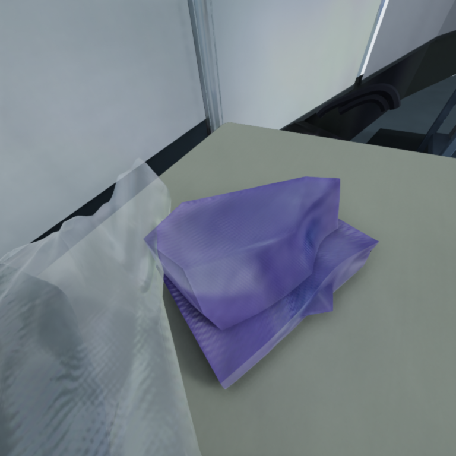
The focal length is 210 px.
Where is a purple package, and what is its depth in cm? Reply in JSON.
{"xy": [268, 278], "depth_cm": 11.2}
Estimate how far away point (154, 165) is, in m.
0.56
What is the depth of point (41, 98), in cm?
31.9
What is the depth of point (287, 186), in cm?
12.9
